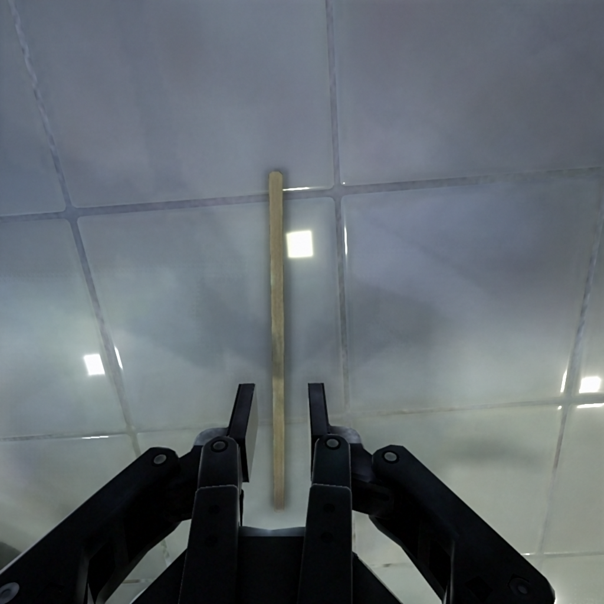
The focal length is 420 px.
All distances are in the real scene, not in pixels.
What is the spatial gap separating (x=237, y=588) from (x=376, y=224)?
136 millimetres

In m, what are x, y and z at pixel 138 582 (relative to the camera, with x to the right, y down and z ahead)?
(-0.101, 0.173, 0.259)

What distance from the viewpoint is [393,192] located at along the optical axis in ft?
0.566

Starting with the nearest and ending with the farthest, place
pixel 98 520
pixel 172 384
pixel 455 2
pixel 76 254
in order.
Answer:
pixel 98 520
pixel 455 2
pixel 76 254
pixel 172 384

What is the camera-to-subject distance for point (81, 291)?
188mm

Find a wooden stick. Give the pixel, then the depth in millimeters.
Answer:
(275, 222), 174 millimeters

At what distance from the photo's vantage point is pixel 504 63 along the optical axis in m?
0.155

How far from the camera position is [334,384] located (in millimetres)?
206

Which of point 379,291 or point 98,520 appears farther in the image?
point 379,291

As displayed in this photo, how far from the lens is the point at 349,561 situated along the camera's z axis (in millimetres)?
98

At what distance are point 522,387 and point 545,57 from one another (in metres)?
0.144

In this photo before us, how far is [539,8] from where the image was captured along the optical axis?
14.9 cm

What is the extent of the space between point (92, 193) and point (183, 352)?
8.0 centimetres

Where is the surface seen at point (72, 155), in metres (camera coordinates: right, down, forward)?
(-0.091, -0.058, 0.167)

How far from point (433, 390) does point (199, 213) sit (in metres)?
0.139

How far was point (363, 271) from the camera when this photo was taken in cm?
18.5

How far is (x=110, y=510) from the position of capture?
0.381 feet

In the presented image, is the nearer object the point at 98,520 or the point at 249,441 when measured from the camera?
the point at 98,520
